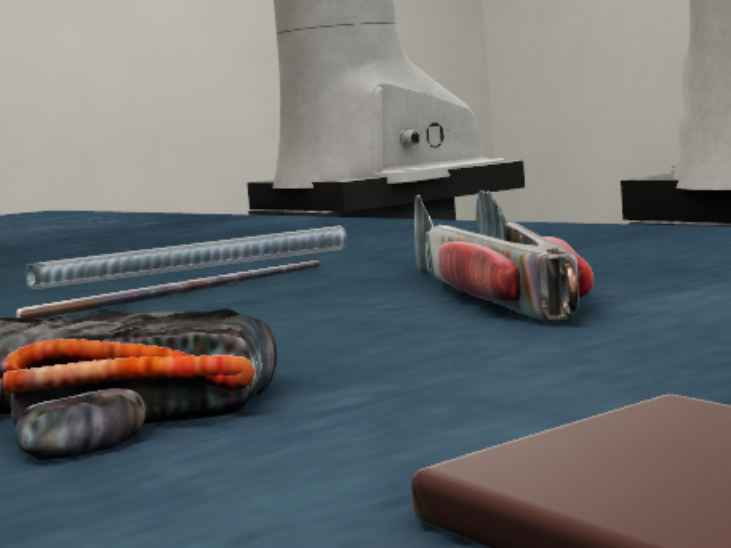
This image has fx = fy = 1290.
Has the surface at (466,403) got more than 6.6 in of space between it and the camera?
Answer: yep
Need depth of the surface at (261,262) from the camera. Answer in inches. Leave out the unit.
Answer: 29.1
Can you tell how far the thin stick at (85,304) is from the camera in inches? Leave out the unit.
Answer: 23.3
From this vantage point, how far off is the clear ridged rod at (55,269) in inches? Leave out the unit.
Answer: 27.5
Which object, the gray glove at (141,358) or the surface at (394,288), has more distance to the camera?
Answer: surface at (394,288)
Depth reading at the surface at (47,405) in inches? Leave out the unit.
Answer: 13.2
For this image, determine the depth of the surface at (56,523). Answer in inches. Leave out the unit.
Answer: 10.6
